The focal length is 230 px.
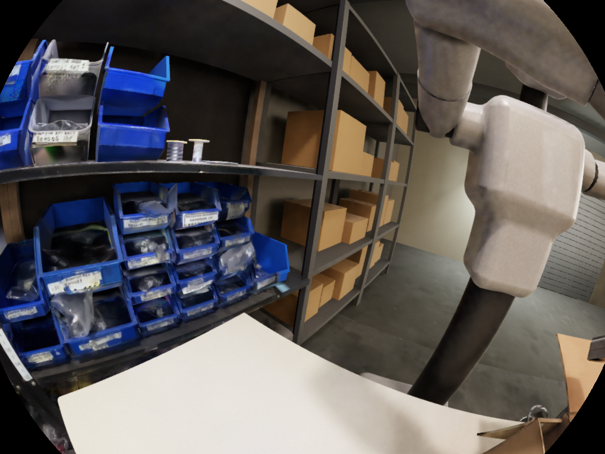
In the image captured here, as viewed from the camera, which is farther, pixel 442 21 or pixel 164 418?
pixel 164 418

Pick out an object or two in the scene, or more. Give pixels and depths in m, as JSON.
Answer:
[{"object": "grey bin", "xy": [71, 141], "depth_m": 0.230}, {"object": "blue bin", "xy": [112, 139], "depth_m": 0.294}, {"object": "large parts bin", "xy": [95, 208], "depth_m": 0.530}]

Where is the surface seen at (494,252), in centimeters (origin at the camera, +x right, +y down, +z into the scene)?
(35.9, 4.8, 32.0)

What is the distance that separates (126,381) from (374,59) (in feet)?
6.380

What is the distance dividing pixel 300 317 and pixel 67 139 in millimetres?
1132

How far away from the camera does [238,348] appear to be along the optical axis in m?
0.516

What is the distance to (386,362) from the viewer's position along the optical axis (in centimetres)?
124.7

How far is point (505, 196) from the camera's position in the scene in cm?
28.0

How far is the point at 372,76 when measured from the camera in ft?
4.234

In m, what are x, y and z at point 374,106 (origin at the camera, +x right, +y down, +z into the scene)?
(0.423, -0.715, 1.174)

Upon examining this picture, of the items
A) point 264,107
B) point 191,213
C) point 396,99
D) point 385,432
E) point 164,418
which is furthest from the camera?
point 396,99

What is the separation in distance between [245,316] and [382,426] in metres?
0.492

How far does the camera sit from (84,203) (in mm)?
490

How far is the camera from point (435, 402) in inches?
16.57

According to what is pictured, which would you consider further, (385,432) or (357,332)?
(357,332)

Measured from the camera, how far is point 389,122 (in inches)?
58.40

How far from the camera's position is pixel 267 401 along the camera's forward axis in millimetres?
377

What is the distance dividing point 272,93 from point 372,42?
704mm
